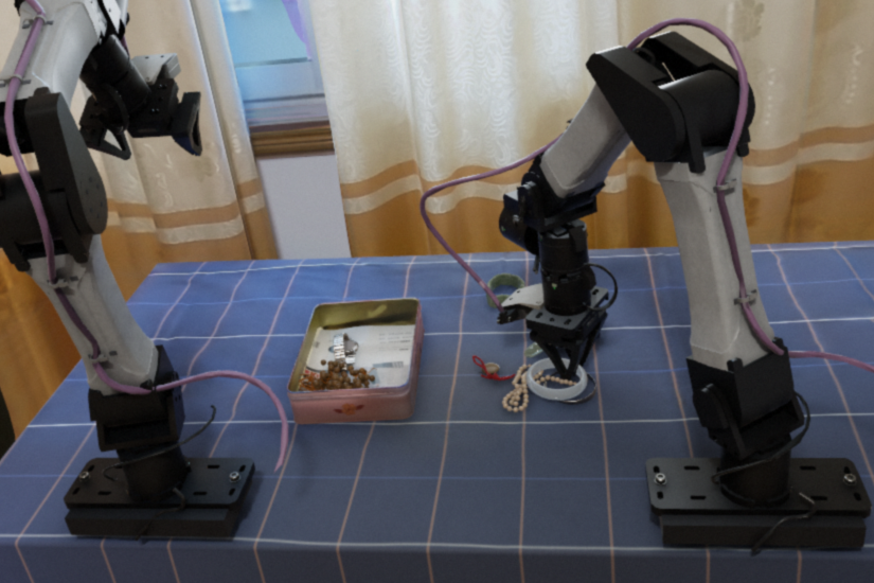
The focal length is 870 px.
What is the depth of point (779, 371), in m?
0.789
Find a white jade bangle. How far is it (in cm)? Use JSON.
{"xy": [542, 366], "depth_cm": 110.2}
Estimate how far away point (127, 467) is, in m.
0.905
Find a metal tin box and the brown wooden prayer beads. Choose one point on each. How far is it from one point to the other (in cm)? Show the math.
Metal tin box: pixel (345, 406), depth ≈ 106.0 cm
Brown wooden prayer beads: pixel (334, 369), depth ≈ 112.4 cm
Difference in the image plane ≈ 4.0 cm
Depth difference = 112.4 − 106.0 = 6.4 cm
Distance = √(difference in the image plane² + depth difference²) = √(4.0² + 6.4²) = 7.5 cm
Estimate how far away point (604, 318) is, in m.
1.069
